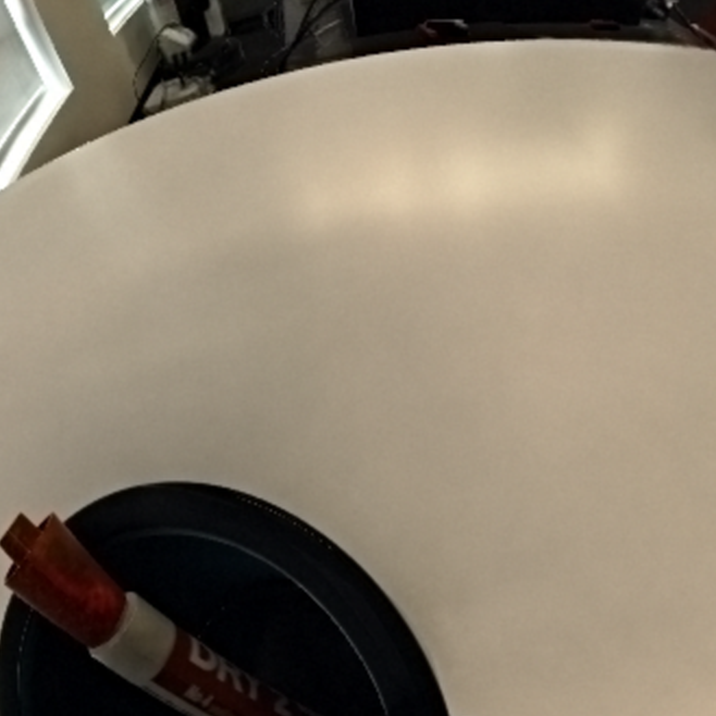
1. So how far is the spot at pixel 299,177 from the spot at pixel 647,353 in cm? Round it. Digits only.
21
2. From the camera, how far is the spot at pixel 299,177 in cm? Round it. Digits only.
28
3. how far the spot at pixel 390,684 from the spot at pixel 458,401
Report lengths in cm. Round it. Digits only.
13
4. Find the distance between the spot at pixel 647,353 and the camera. Report lengths in cm. Round it. Digits only.
18
